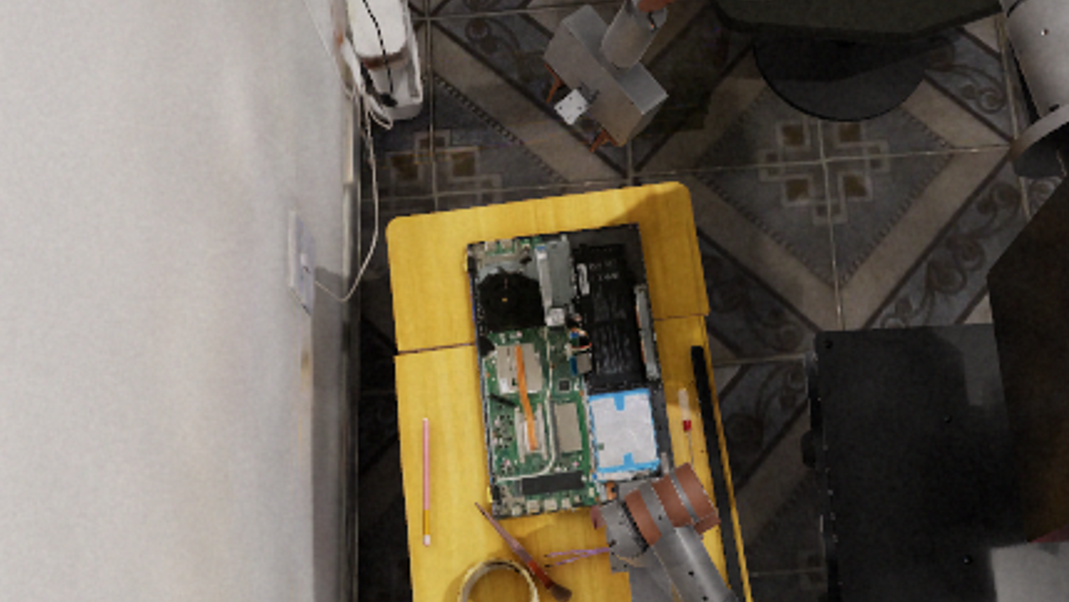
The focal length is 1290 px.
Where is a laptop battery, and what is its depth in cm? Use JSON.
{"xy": [615, 302], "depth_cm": 162.1}
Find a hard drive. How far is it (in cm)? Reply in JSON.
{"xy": [635, 421], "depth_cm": 157.8}
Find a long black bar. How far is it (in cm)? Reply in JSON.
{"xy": [727, 541], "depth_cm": 154.0}
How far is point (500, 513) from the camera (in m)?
1.543
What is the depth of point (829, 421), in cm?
179.2
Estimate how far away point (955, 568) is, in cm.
173.5
